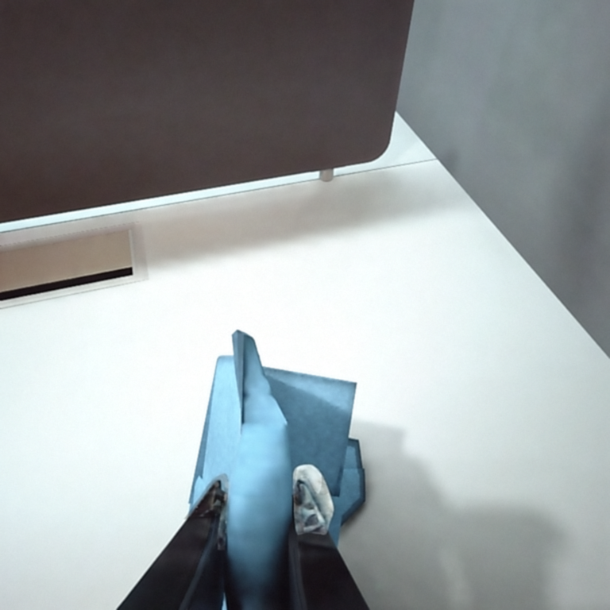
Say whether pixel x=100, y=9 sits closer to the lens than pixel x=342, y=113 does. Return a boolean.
true
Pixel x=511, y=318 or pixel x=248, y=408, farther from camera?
I think pixel x=511, y=318.
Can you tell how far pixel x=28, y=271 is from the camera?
About 616 millimeters.
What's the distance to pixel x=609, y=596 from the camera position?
389 millimeters, roughly.
